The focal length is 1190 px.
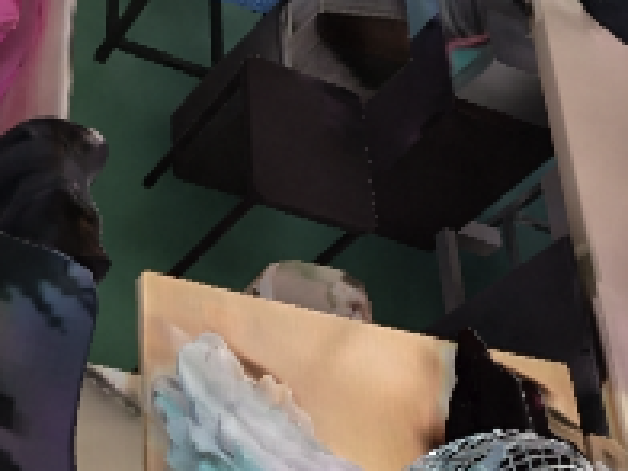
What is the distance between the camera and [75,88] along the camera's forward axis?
2.571 m

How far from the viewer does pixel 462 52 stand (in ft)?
7.959

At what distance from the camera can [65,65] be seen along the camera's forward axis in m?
1.622

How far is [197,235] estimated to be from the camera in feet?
8.425

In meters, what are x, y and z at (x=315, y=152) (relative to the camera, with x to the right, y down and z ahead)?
(0.001, -0.153, 2.223)

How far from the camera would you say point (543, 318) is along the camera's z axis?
2216 millimetres

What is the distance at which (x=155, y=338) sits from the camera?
4.829ft

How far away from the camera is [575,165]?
2.164 metres

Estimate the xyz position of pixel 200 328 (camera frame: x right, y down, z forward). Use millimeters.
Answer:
(-147, 119, 1520)

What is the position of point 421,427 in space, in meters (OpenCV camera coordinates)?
(0.147, 0.267, 1.657)

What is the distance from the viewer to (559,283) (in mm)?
2208

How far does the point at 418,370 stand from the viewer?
1.709 m
